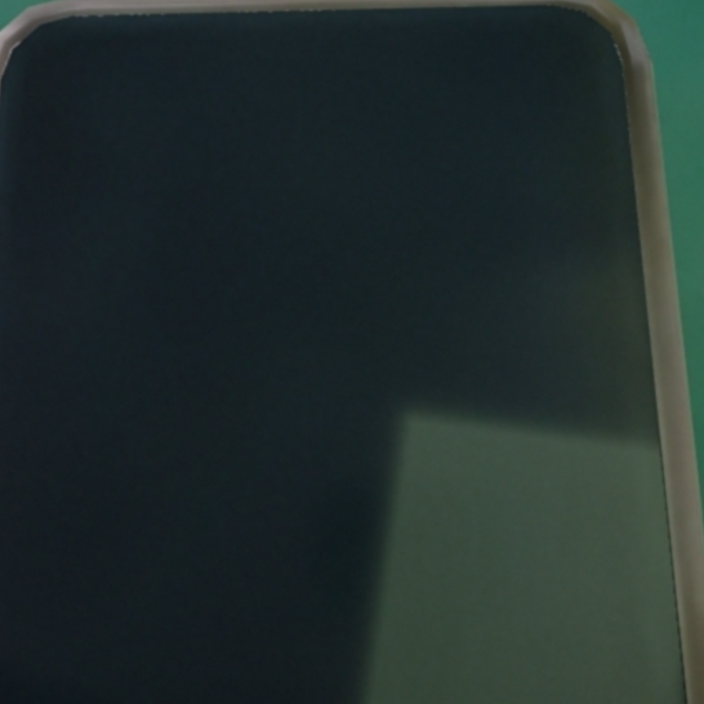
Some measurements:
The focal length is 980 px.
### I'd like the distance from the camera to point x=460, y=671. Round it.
9 centimeters

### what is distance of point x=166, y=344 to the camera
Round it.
11 centimeters

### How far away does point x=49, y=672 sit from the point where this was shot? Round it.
10 centimeters

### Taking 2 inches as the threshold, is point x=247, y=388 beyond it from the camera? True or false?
true

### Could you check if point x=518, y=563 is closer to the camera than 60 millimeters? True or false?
false

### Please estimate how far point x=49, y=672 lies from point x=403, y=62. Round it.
8 centimeters

